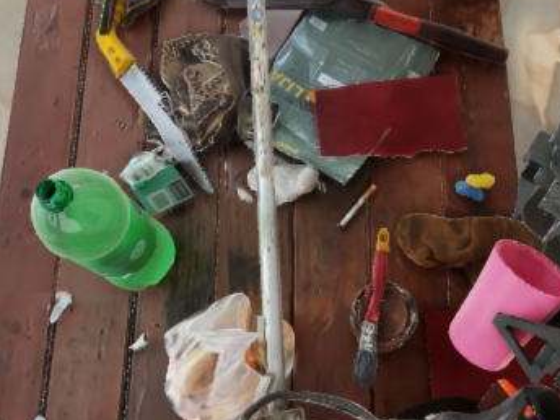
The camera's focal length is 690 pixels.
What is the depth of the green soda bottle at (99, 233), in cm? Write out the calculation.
Real size ≈ 9.1 cm
Opposite edges: (74, 261), (131, 199)
Size in pixels = √((131 − 74)² + (261 − 199)²) = 84 px
Distance from the camera = focal length × real size / size in pixels = 690 × 9.1 / 84 = 74.8 cm
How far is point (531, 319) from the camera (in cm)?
76.1
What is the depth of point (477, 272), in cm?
93.5
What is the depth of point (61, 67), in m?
1.090
